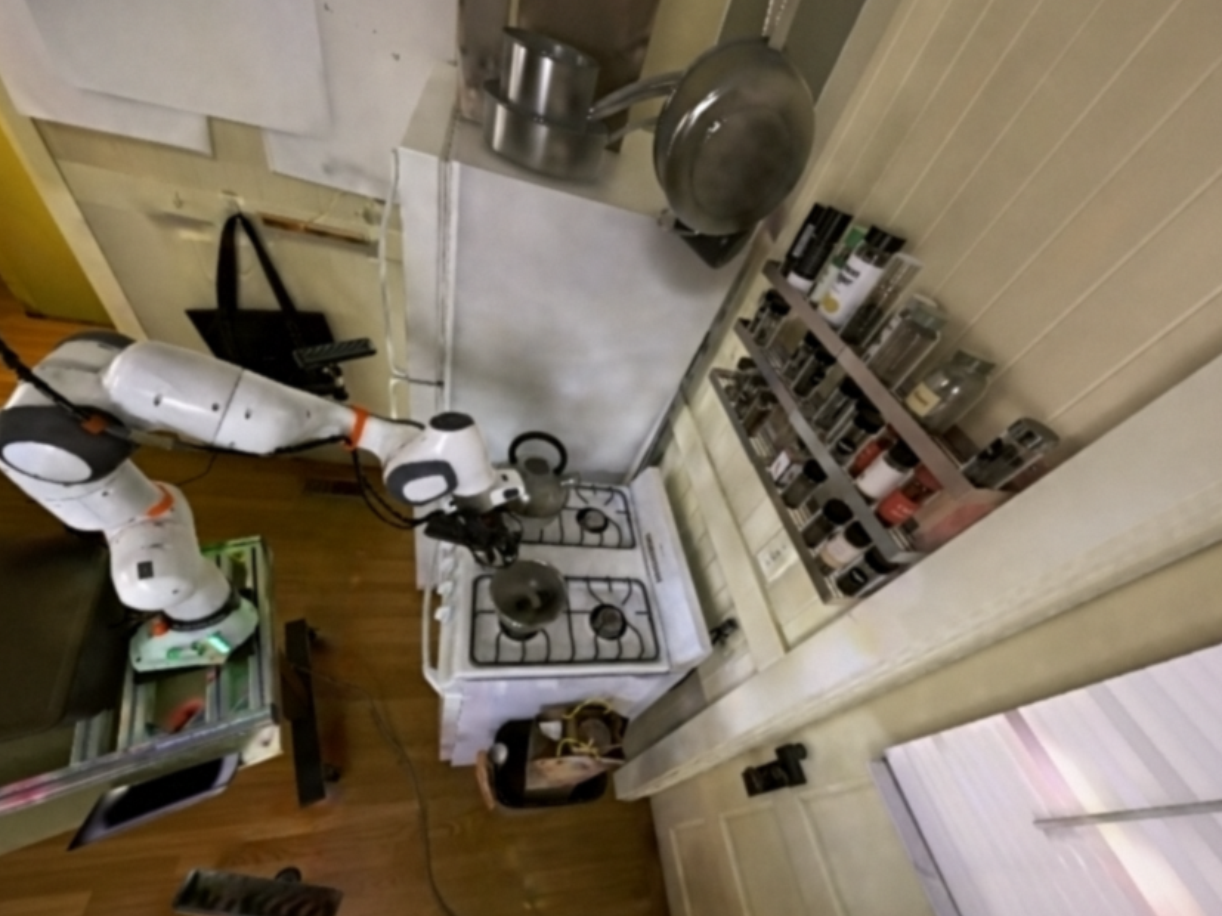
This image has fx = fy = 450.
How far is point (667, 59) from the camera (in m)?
1.333
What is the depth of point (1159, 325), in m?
0.438
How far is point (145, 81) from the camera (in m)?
1.232
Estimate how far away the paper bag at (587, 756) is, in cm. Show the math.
True size ~ 25.2 cm
Opposite edges: (529, 747), (625, 762)
Size in the image = sqrt((625 - 529)**2 + (762 - 747)**2) = 97 px
Distance = focal length * true size / size in the image = 450 * 25.2 / 97 = 116.9 cm
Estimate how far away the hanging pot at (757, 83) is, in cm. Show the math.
True size ~ 19.5 cm
Opposite edges: (673, 84), (809, 90)
Size in the image = sqrt((809 - 673)**2 + (90 - 84)**2) = 136 px
Distance = focal length * true size / size in the image = 450 * 19.5 / 136 = 64.5 cm
